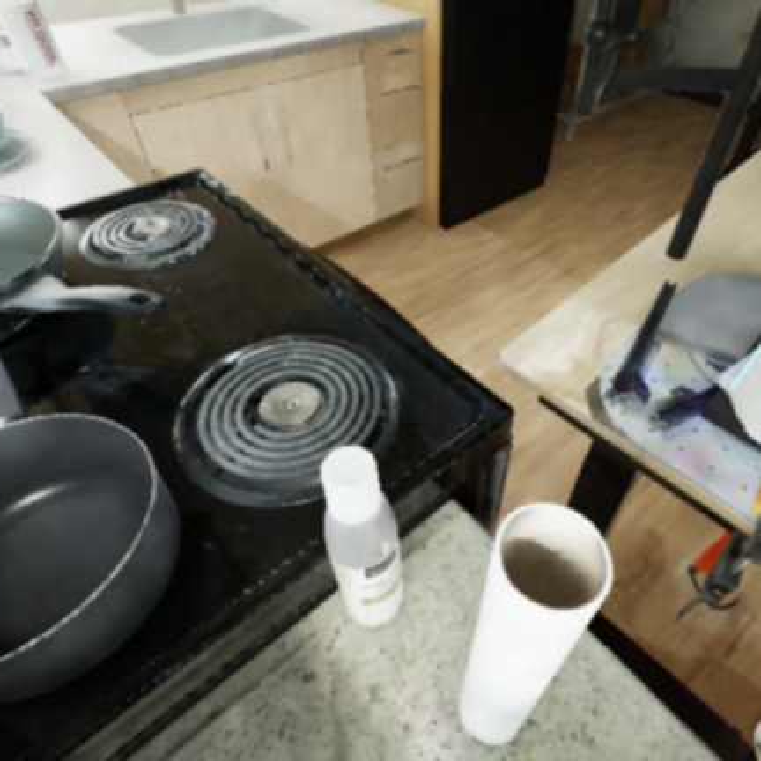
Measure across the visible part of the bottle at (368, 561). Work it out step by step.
Real span ≈ 4.9 cm
Edge pixels: (334, 571), (399, 553)
Apparent span = √((399 - 334)² + (571 - 553)²) = 67 px
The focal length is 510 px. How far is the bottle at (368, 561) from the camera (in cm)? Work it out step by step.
Distance from the camera = focal length · real span / apparent span = 510 · 4.9 / 67 = 37.3 cm
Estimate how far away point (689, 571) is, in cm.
138.7
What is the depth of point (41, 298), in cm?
56.0
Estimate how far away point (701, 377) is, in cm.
71.8
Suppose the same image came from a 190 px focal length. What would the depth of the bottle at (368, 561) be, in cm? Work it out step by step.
Distance from the camera = focal length · real span / apparent span = 190 · 4.9 / 67 = 13.9 cm
